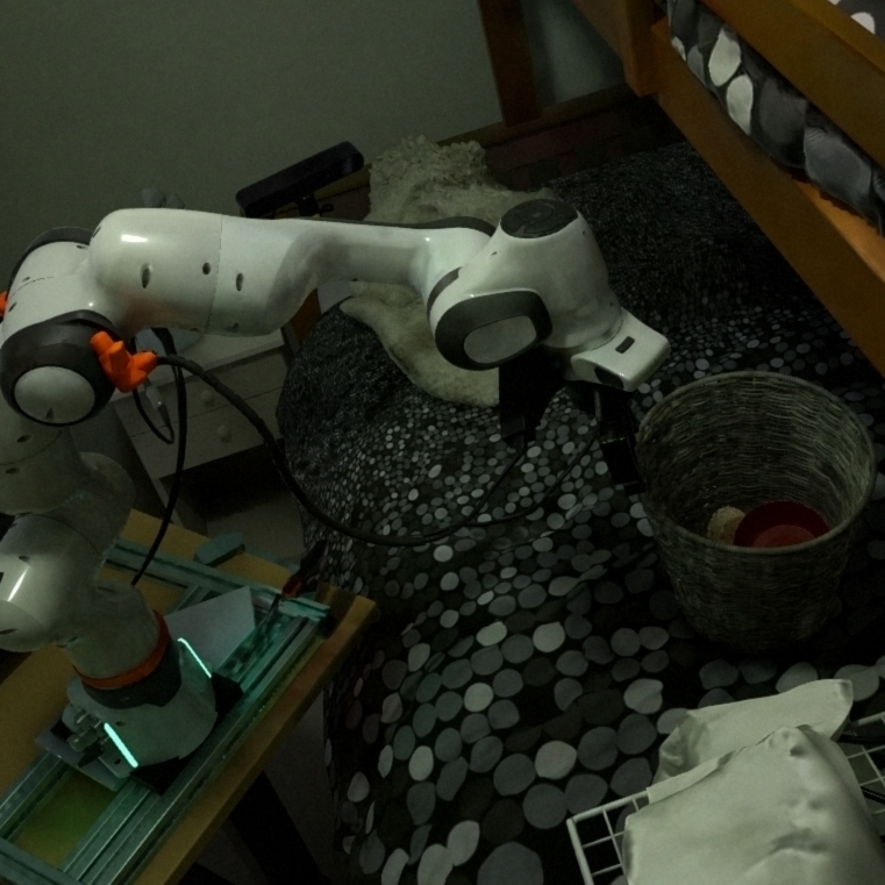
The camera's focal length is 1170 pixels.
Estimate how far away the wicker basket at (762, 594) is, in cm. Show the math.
True size ≈ 34.0 cm
Edge pixels: (719, 374), (817, 631)
Size in the image = √((817 − 719)² + (631 − 374)²) = 275 px
Distance from the camera = focal length × true size / size in the image = 1170 × 34.0 / 275 = 144.7 cm
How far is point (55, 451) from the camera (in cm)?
116.9
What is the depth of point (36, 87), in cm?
235.2
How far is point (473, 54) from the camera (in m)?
2.452
